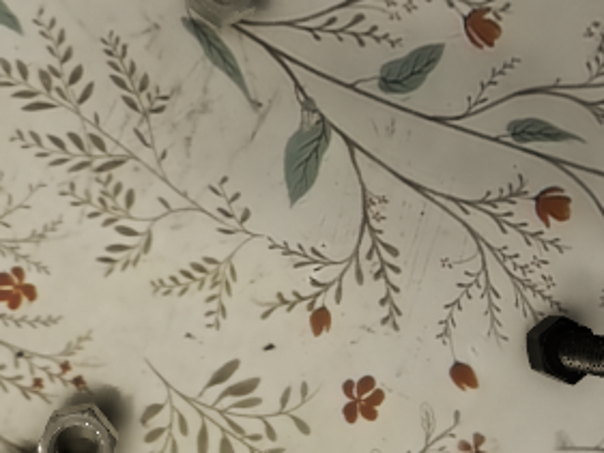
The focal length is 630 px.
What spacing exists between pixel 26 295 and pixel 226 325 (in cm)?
7.0

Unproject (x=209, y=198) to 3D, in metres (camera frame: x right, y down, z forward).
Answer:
(-0.034, -0.010, 0.224)

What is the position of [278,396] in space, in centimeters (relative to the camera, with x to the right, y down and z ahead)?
(-1.0, 6.0, 22.5)

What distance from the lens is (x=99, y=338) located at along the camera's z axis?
0.210m

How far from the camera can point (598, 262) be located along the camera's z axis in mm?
263

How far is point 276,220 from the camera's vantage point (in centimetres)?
23.0

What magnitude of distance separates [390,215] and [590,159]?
8.6 centimetres

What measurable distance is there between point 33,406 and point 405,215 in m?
0.149

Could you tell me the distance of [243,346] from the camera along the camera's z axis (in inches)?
8.78

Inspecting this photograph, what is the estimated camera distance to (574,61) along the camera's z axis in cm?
26.8

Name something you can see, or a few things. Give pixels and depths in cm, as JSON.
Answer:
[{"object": "silver nut", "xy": [61, 421], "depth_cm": 19.2}]

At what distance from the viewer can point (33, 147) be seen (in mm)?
208

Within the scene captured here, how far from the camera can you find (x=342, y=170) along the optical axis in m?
0.238

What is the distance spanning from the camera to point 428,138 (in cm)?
24.8
